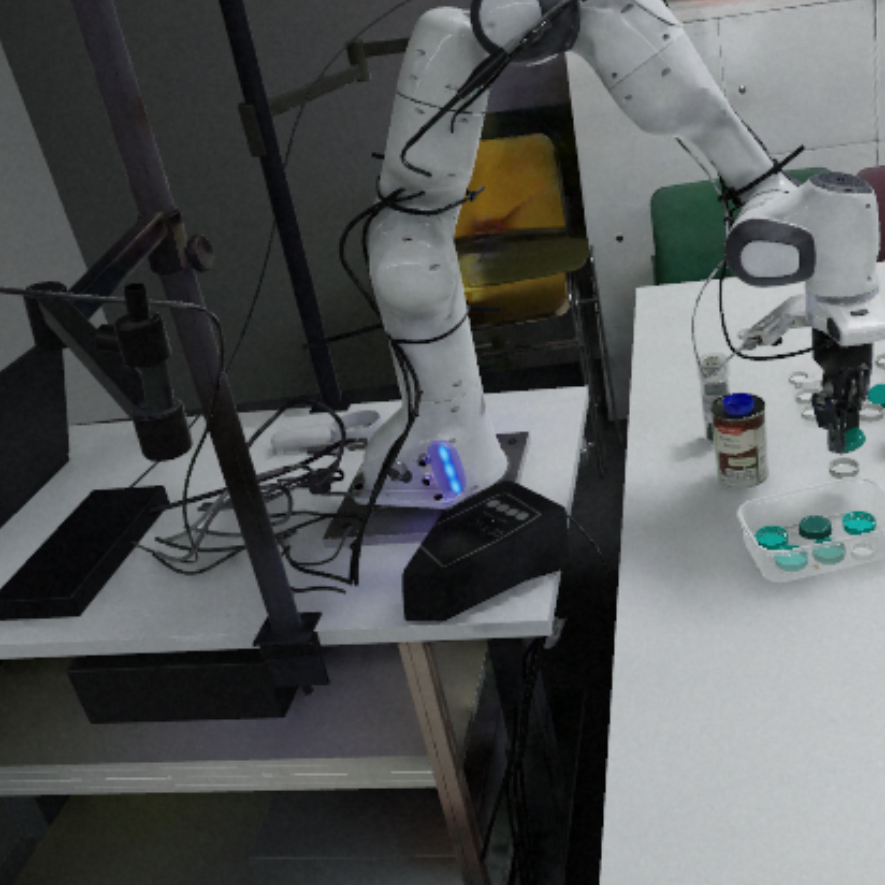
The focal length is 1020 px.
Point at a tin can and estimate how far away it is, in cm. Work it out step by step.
Position in the image: (737, 447)
Edges: (713, 443), (766, 439)
Size in the image = sqrt((766 - 713)**2 + (443 - 439)**2) = 53 px
Physical size ~ 7.2 cm
Distance from the camera = focal length * physical size / size in the image = 1020 * 7.2 / 53 = 138.6 cm
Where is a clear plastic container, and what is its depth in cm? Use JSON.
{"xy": [780, 561], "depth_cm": 120.8}
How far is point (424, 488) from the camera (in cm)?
141.7
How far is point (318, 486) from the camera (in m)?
1.444
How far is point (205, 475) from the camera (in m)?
1.628
